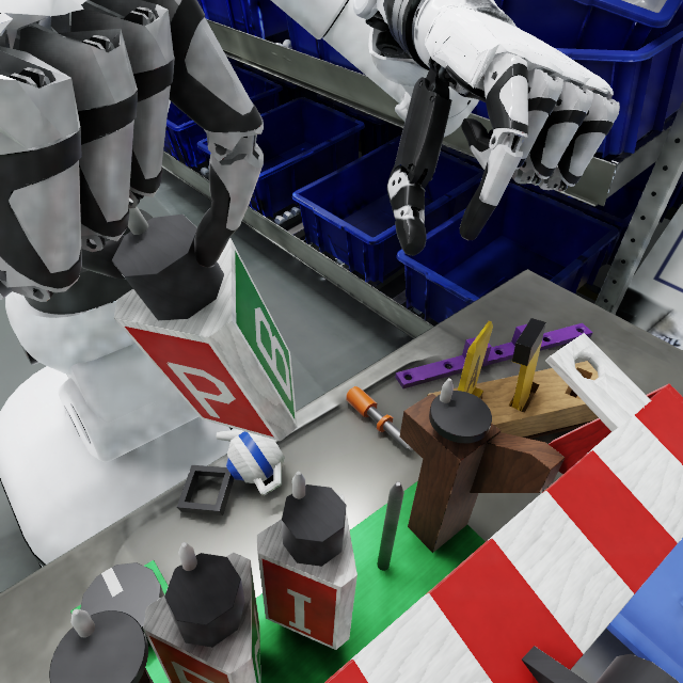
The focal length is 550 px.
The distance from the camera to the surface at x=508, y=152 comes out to 0.240 metres.
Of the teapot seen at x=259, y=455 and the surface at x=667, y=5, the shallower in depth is the teapot seen at x=259, y=455.
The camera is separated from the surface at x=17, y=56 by 0.089 metres.
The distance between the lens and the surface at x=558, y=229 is 1.538 metres.
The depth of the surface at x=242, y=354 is 0.194 metres.
